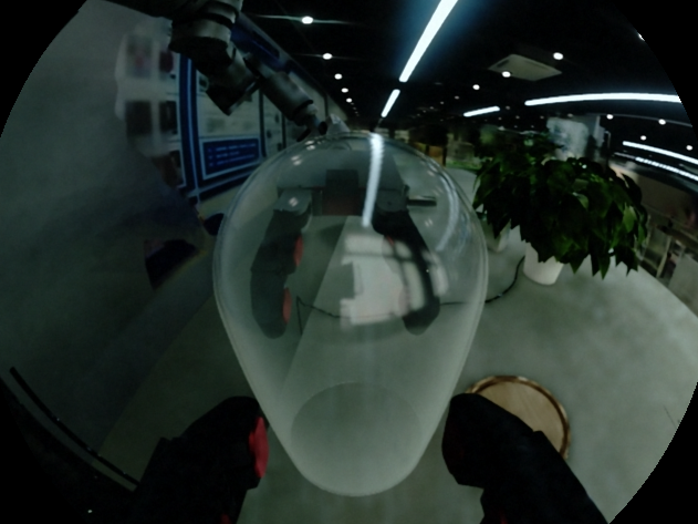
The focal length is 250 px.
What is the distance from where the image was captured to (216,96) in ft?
1.456

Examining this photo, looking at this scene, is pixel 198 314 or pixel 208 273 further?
pixel 208 273

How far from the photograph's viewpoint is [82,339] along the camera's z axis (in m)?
0.640

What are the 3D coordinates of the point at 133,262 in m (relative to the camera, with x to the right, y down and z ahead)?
(-1.143, 0.001, 1.010)

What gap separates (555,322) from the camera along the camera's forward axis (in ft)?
1.245

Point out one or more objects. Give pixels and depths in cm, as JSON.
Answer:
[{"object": "clear dome cover", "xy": [339, 296], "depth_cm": 7.1}, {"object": "green potted plant", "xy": [564, 228], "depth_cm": 32.7}]

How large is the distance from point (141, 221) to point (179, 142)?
60.4 centimetres

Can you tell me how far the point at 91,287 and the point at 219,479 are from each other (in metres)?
1.284

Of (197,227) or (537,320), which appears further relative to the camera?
(197,227)

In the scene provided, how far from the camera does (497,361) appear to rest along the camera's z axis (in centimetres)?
32.5

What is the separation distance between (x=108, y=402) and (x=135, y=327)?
0.449 m

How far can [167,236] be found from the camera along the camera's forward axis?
4.232ft

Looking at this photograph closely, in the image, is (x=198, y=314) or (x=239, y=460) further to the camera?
(x=198, y=314)

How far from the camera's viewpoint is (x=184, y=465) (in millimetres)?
67

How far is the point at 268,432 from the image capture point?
24.3cm

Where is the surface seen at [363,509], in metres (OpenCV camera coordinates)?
(0.014, 0.238, 0.164)

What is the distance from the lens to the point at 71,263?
0.612 m

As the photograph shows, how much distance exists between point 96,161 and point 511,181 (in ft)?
5.020
